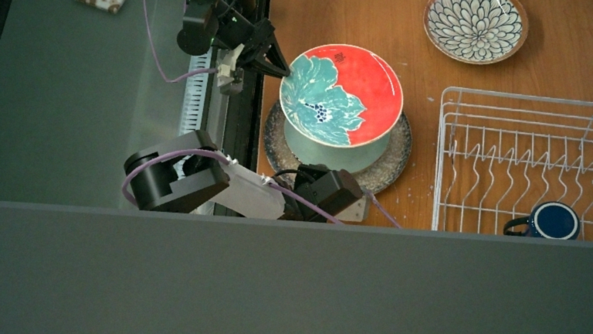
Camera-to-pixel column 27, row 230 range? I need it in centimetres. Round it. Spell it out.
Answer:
Seventy-two centimetres.
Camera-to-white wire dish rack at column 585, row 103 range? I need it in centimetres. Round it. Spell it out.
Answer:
One hundred sixty-nine centimetres.
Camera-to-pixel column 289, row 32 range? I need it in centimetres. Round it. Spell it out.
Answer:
One hundred ninety-two centimetres.
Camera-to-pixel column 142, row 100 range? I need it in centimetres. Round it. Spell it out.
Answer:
One hundred eighty-four centimetres.
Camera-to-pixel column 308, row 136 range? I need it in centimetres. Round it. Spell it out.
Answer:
One hundred sixty-two centimetres.
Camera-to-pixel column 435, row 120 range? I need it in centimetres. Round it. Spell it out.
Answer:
One hundred eighty-one centimetres.
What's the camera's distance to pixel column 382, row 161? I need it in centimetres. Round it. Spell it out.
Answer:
One hundred seventy-six centimetres.
